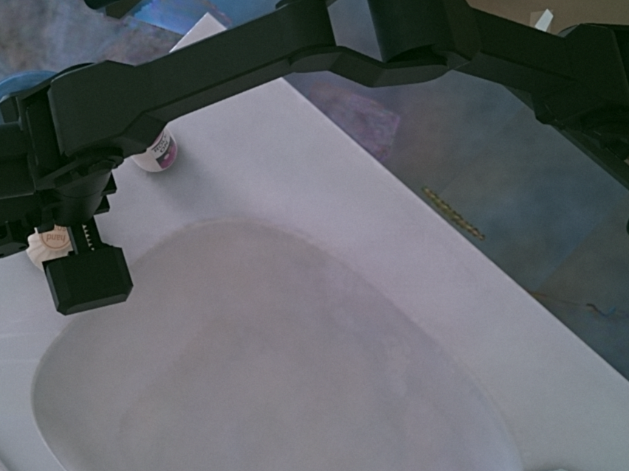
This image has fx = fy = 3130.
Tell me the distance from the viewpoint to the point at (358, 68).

2.27 metres

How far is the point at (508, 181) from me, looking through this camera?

3.45 metres

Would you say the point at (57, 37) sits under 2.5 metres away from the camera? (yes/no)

no

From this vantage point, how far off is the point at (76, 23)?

3.57 metres

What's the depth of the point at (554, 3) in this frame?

2.66 metres

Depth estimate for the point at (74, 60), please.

3.56 metres

